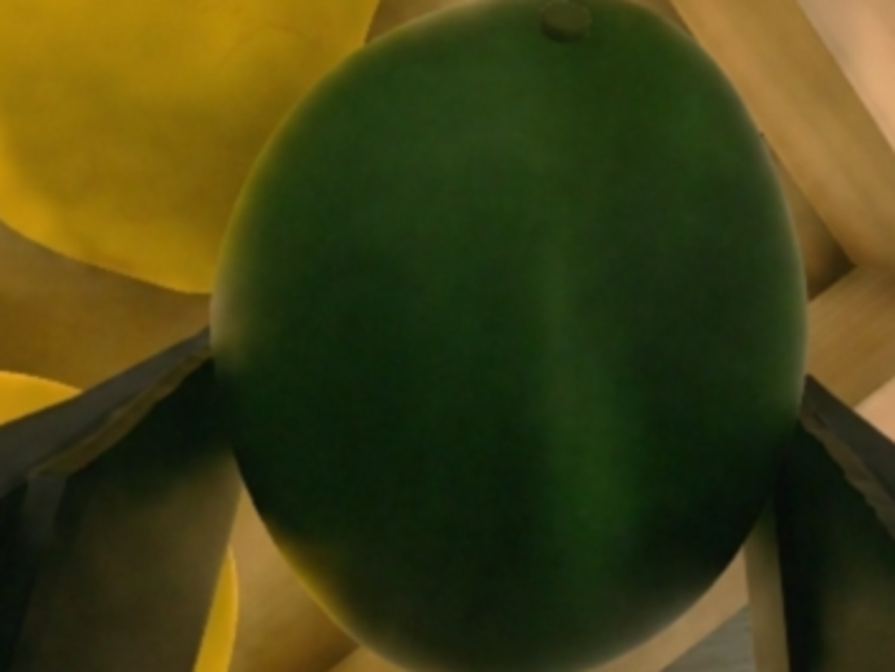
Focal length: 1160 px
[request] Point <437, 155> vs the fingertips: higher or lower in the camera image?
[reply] In the camera image, point <437, 155> appears higher than the fingertips.
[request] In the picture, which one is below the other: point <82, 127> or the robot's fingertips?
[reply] In the picture, the robot's fingertips are below point <82, 127>.
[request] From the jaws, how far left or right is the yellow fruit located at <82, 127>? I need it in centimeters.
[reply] Just about 5.9 cm left.
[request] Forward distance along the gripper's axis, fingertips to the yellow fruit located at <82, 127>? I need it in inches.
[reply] It's 0.9 in.
